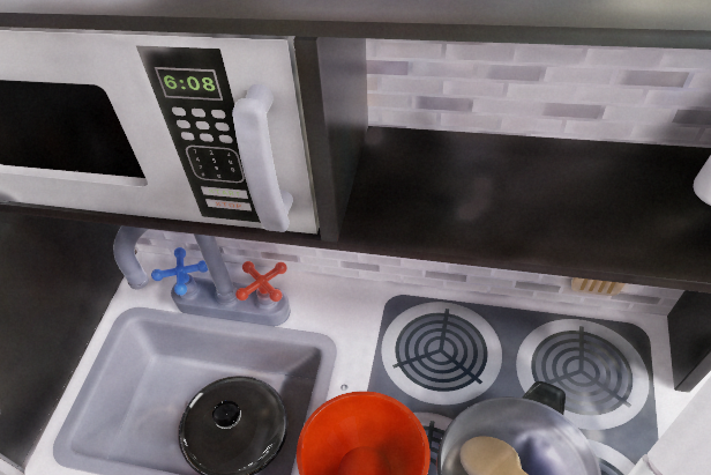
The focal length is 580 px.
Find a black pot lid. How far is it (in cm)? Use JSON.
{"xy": [221, 438], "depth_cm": 60.9}
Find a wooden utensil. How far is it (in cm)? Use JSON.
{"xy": [499, 458], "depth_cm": 48.8}
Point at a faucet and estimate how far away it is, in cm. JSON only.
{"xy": [128, 265], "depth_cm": 51.8}
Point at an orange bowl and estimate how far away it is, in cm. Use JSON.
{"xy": [351, 431], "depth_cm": 53.0}
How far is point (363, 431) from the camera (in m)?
0.531
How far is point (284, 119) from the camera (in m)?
0.334
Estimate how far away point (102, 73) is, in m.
0.337
